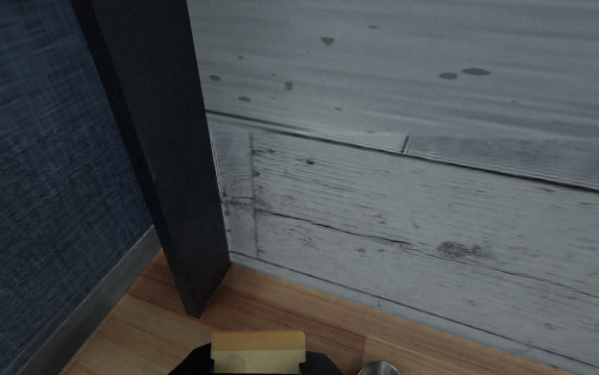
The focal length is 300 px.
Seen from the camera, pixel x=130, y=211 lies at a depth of 22.2 cm.
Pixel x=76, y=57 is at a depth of 15.9 cm.
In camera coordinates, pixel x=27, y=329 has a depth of 15.8 cm.
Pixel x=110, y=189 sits 20.0 cm from the camera.
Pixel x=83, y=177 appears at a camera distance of 17.7 cm.
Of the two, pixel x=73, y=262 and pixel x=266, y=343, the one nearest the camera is pixel x=266, y=343.
